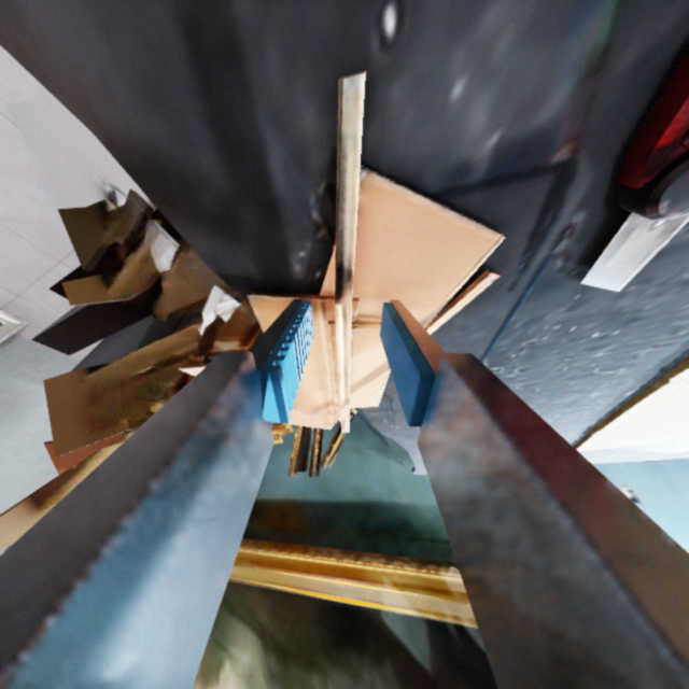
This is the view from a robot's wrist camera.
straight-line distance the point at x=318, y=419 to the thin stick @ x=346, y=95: 229 millimetres
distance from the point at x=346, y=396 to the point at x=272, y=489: 709 millimetres
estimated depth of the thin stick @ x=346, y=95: 47 millimetres
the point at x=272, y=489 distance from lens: 676 millimetres
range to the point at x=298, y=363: 62 millimetres
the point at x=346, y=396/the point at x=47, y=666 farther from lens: the point at x=346, y=396
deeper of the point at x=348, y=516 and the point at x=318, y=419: the point at x=348, y=516
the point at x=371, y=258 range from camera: 88 millimetres
